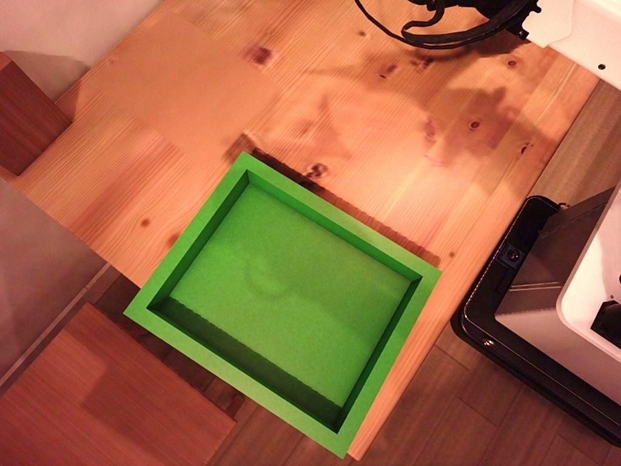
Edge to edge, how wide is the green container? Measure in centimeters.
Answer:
35.6
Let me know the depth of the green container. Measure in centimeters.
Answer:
65.1
